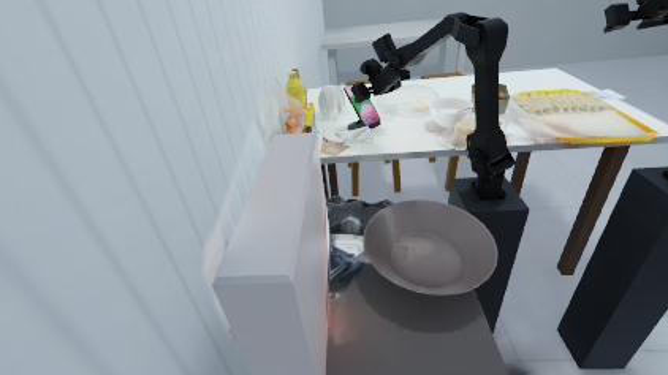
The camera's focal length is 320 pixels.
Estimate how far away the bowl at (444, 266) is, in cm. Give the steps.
Actual size ≈ 23.6 cm
Edges: (364, 247), (497, 247)
Size in pixels = 497 − 364 = 133 px
Depth = focal length × actual size / size in pixels = 320 × 23.6 / 133 = 56.8 cm
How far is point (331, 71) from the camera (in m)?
2.696
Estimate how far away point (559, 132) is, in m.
1.016
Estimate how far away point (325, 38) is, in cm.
274.4
